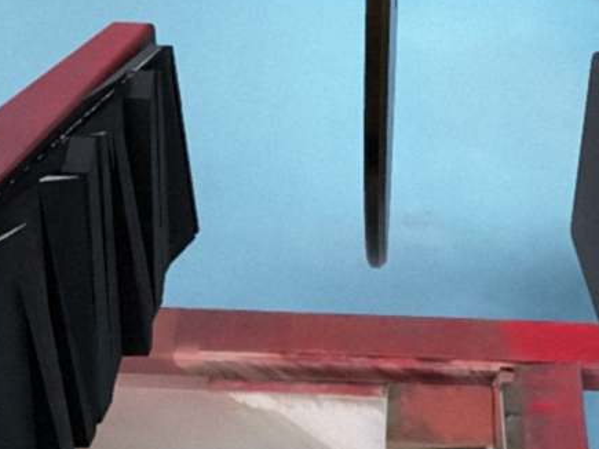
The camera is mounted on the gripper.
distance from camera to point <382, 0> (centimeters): 10.5
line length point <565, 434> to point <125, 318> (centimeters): 42.6
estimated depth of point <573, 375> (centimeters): 47.5
